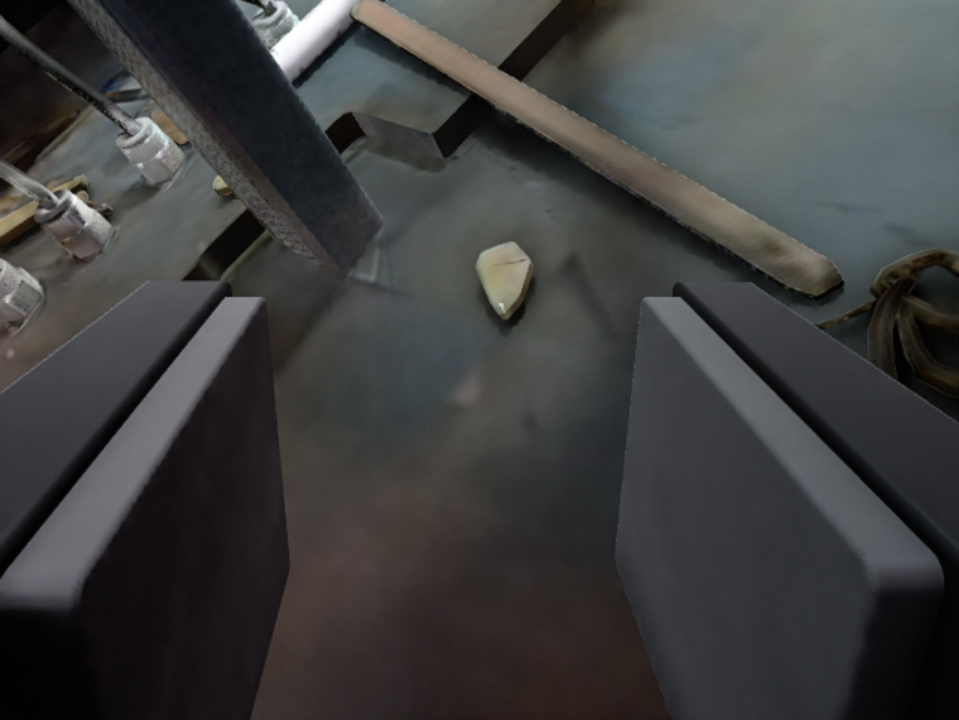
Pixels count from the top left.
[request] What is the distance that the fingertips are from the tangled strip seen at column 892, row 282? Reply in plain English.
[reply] Straight-line range from the fingertips to the tangled strip seen at column 892, row 282: 15.9 centimeters.
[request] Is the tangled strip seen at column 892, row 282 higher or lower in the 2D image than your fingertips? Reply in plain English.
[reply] In the 2D image, the tangled strip seen at column 892, row 282 appears higher than the fingertips.
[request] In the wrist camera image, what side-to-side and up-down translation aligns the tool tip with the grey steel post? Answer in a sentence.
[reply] The end effector points straight at the grey steel post after shifting 4.9 centimeters to the left and 1.1 centimeters up.
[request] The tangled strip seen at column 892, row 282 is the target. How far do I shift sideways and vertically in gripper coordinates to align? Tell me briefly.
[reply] You'd move 11.0 centimeters to the right and 2.2 centimeters down.
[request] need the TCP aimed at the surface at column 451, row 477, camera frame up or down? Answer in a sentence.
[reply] Per the wrist feed, pointing the jaws at the surface at column 451, row 477 needs a move down.
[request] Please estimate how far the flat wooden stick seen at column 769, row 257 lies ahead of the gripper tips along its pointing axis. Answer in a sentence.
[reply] Looking down the gripper's axis, the fingertips are behind the flat wooden stick by 13.5 centimeters.
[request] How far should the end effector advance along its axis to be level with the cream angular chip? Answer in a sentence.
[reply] The forward offset of the cream angular chip from the gripper's fingertips along the gripper's axis is 16.6 centimeters.
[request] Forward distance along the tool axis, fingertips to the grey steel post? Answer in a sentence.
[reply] The fingertips would come level with the grey steel post after a forward move of 18.5 centimeters.
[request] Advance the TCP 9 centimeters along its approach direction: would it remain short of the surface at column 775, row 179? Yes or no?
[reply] yes
